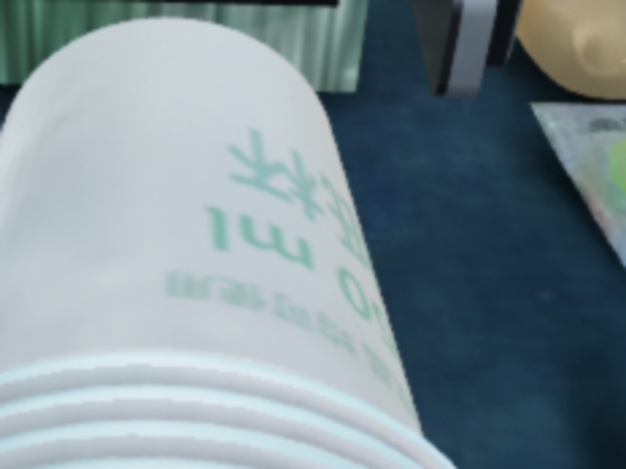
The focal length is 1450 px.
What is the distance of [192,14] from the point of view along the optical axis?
67.3cm

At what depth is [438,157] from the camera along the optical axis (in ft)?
2.211

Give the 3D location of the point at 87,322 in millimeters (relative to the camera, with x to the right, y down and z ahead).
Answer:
(-22, 9, 140)

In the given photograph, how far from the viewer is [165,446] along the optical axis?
0.119 meters

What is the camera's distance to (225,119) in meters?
0.179

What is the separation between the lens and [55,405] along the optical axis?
123mm

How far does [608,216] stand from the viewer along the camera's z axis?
0.634m

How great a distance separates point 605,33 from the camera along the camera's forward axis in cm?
66.1

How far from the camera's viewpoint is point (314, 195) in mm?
175

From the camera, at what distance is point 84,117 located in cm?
17.9
